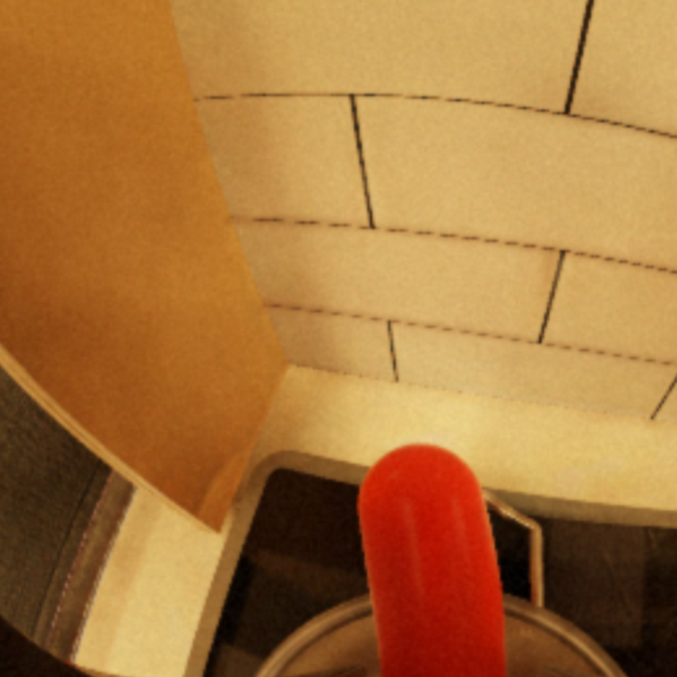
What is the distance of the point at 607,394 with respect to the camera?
5.51 inches

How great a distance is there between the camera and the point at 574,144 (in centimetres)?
8.3

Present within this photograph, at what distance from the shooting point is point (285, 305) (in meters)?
0.163

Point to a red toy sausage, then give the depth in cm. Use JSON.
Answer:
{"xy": [454, 631], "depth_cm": 6.9}

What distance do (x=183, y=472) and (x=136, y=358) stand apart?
0.134ft

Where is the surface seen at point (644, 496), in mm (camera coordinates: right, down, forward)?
(100, 54, 125)

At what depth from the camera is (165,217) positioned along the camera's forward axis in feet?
0.363

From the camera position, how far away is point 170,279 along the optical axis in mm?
117

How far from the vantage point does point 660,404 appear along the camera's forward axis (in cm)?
13.4

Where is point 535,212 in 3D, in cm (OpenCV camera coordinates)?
(4.5, -3.1, 10.0)

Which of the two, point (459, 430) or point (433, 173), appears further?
point (459, 430)

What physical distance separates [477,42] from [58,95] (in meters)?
0.082

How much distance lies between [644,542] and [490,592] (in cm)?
7.8

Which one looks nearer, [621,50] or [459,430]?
[621,50]

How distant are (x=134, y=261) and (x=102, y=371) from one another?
0.026 meters

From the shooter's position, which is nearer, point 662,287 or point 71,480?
point 662,287

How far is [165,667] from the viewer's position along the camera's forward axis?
4.86 inches

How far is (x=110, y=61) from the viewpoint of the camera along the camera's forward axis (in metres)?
0.080
